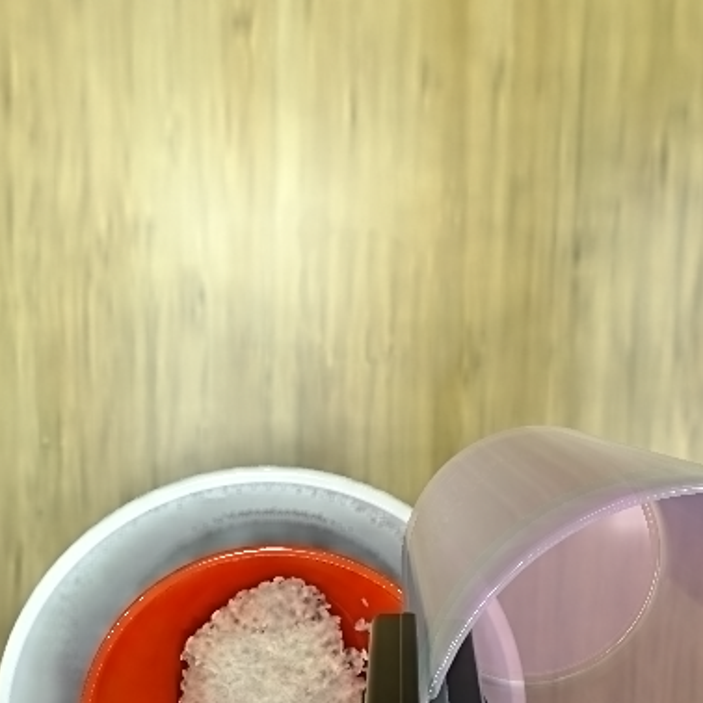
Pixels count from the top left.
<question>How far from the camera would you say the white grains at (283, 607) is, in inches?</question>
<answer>11.7</answer>
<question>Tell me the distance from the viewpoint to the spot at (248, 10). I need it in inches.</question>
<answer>11.5</answer>
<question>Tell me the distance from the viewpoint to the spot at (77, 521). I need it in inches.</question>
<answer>12.0</answer>
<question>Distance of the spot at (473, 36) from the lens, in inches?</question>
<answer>11.6</answer>
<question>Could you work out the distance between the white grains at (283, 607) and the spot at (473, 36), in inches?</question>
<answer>7.9</answer>
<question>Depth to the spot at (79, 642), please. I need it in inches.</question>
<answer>11.1</answer>
